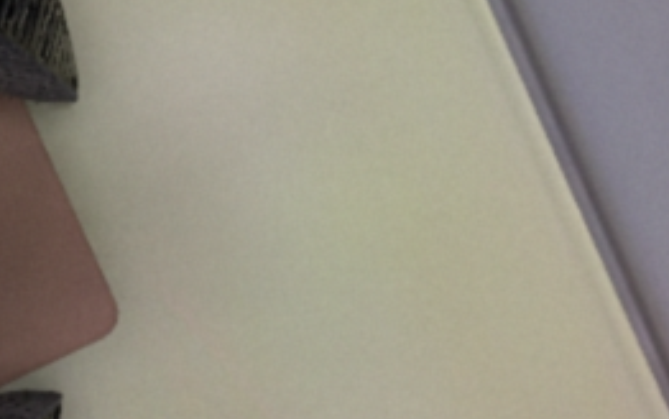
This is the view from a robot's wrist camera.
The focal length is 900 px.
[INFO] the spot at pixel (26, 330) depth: 19.2 cm.
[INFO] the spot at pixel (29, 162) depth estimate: 19.2 cm.
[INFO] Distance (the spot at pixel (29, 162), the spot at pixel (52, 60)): 3.0 cm.
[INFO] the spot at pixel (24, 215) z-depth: 19.1 cm.
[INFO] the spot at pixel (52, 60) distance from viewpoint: 17.0 cm.
